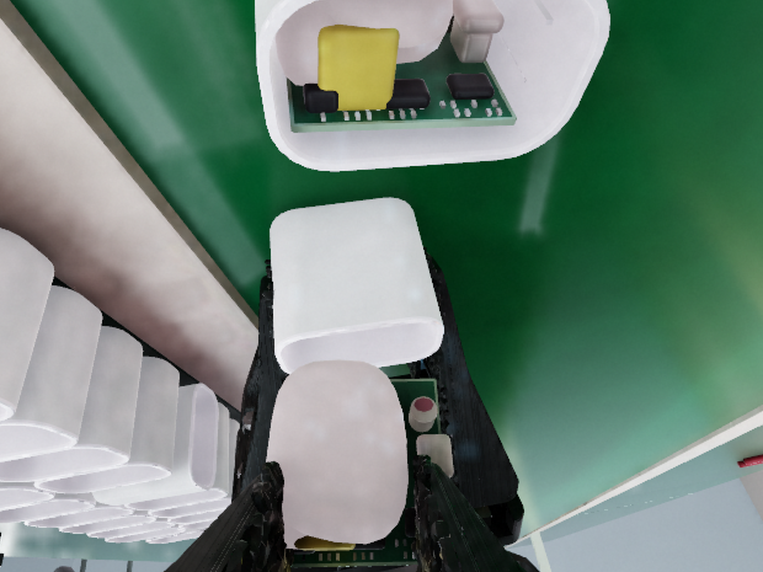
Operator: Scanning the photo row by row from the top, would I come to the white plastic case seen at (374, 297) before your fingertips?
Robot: yes
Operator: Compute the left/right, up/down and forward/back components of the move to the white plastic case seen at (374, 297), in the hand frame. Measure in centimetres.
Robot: right 0.5 centimetres, up 2.5 centimetres, forward 3.8 centimetres
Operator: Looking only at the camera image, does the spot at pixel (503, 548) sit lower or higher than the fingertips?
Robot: lower
